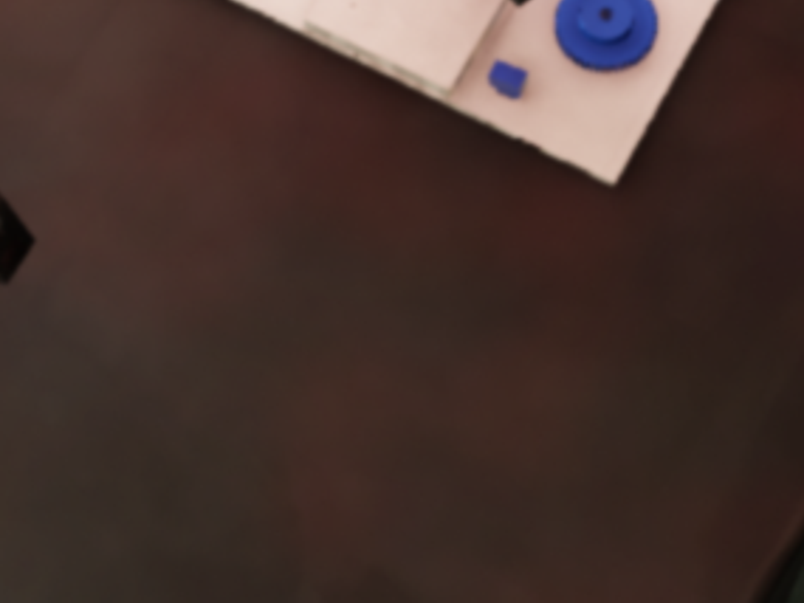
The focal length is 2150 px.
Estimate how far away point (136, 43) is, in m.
1.38
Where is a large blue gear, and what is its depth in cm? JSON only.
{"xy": [605, 15], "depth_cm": 131.9}
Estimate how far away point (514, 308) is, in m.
1.27
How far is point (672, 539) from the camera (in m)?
1.21
